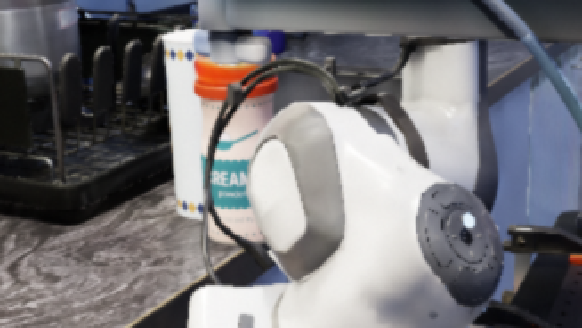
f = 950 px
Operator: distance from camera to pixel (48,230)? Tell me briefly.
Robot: Maybe 36.9 inches.
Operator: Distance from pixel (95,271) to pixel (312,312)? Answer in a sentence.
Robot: It comes to 12.6 inches.
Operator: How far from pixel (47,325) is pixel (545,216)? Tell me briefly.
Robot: 56.9 inches
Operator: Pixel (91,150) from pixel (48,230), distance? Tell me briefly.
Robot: Close to 9.0 inches.
